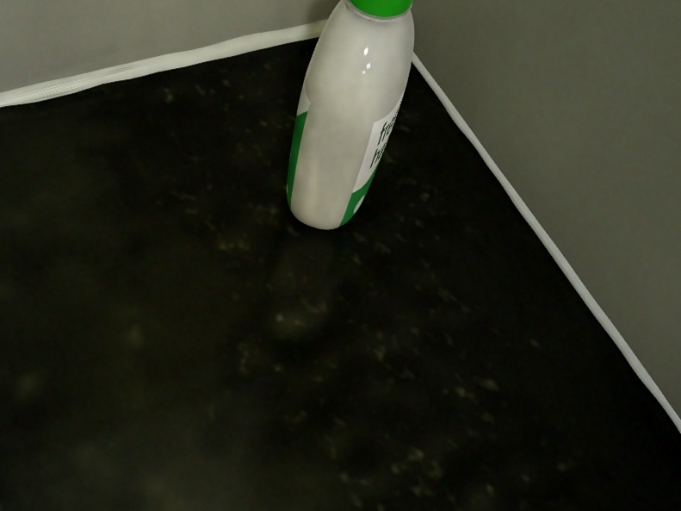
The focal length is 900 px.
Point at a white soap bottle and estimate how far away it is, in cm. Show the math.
Location: (337, 84)
Edges: (299, 98), (393, 125)
Span in pixels = √((393 − 299)² + (125 − 98)²) = 98 px
Actual span ≈ 4.5 cm
Distance from the camera = focal length × actual span ÷ span in pixels = 900 × 4.5 ÷ 98 = 41.3 cm
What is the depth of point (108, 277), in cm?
44.8
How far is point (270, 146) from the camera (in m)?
0.507
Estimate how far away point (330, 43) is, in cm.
38.9
